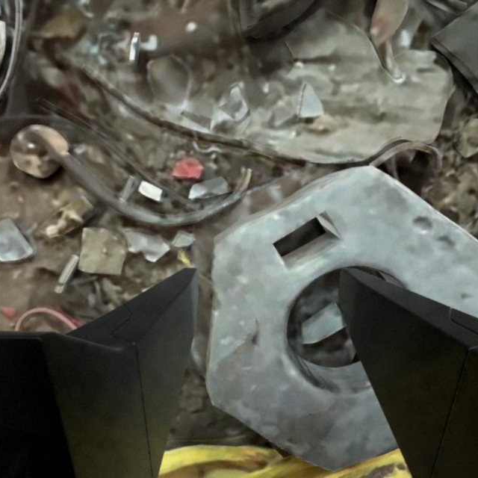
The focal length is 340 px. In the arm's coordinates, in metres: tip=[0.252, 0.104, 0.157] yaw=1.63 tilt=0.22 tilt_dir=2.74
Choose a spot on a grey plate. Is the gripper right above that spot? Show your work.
Grey plate: at (259, 292)
Going straight down, the gripper lands at: (241, 244)
Error right in the image ≈ 0.010 m
Error up in the image ≈ -0.026 m
Image right, in the arm's axes = (cos(yaw), sin(yaw)) = (cos(1.63), sin(1.63)) = (-0.059, 0.998)
Image up, in the arm's axes = (-sin(yaw), cos(yaw)) = (-0.998, -0.059)
Move = error right * image right + error up * image up = 0.010 * (-0.059, 0.998) + (-0.026) * (-0.998, -0.059) = (0.025, 0.012) m
Target = tip + move = (0.252, 0.104) + (0.025, 0.012) = (0.277, 0.116) m
Distance to move = sqrt(0.025^2 + 0.012^2) = 0.028 m
Lined up (within 0.02 m)? 0.028 >= 0.02, so no
